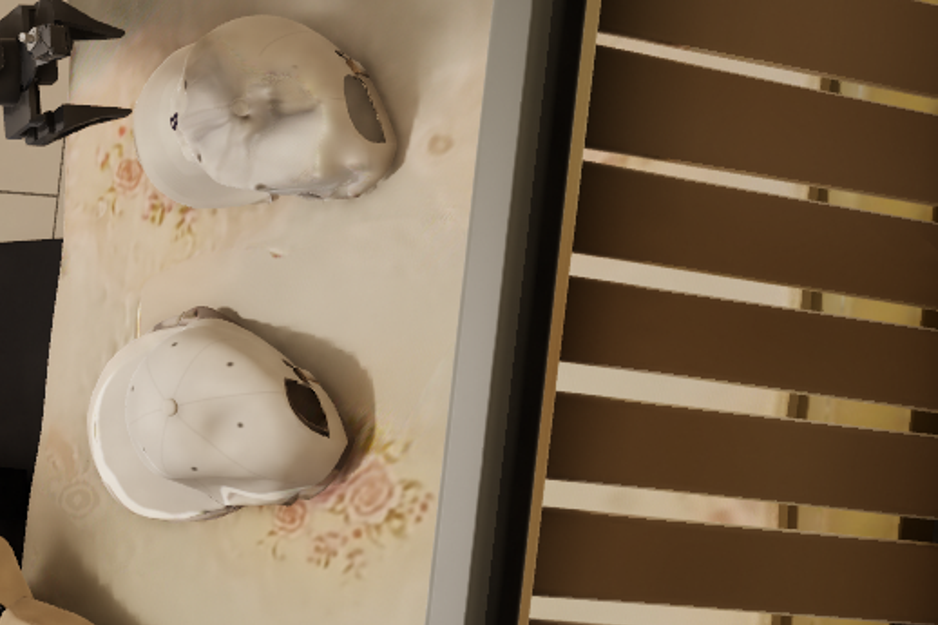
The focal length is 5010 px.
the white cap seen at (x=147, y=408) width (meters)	0.17
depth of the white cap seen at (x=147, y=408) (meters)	4.33
